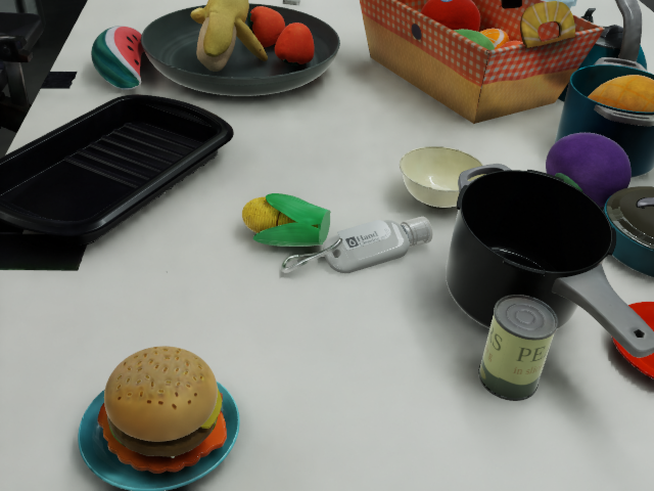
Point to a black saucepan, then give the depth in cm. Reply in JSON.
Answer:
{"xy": [508, 215], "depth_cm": 61.6}

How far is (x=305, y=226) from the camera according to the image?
617 millimetres

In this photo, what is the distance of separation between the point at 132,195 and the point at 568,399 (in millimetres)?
394

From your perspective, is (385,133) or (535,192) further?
(385,133)

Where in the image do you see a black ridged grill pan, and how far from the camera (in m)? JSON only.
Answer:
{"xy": [82, 160], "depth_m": 0.739}

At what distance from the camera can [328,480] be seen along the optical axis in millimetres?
455

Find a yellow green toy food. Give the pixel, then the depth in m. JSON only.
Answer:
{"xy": [313, 228], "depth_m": 0.617}

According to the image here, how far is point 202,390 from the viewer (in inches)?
17.00

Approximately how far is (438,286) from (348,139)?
0.257 meters

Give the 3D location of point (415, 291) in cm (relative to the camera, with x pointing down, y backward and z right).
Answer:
(3.8, -60.6, 7.3)

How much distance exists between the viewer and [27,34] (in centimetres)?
94.3

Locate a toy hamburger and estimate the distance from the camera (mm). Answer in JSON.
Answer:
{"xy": [167, 382], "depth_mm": 426}

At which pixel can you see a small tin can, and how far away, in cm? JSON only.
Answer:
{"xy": [508, 376], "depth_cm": 50.3}

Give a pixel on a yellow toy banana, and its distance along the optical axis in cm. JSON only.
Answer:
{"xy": [214, 18], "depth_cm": 88.1}

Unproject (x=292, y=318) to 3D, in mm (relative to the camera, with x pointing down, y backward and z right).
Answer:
(57, -571, -27)

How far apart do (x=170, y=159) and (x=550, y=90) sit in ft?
1.512

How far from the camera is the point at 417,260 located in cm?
63.9

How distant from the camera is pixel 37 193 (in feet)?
2.252

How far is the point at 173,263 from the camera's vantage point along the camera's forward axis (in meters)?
0.618

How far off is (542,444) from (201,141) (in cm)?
46.9

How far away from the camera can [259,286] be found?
0.599 m

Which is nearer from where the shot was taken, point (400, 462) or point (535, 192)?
point (400, 462)
